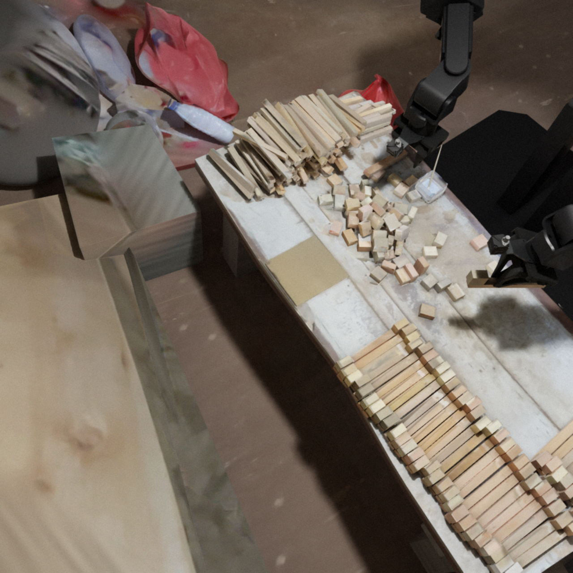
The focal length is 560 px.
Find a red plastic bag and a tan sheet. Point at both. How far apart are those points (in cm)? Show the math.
Red plastic bag: at (194, 59), depth: about 172.4 cm
Tan sheet: at (307, 262), depth: about 120.3 cm
Offset in the image plane: about 72.2 cm
Depth offset = 172.4 - 120.3 = 52.1 cm
Distance = sqrt(offset in the image plane^2 + depth offset^2) = sqrt(72.2^2 + 52.1^2) = 89.0 cm
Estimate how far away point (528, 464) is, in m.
1.01
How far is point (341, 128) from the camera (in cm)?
129.3
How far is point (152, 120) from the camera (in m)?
1.70
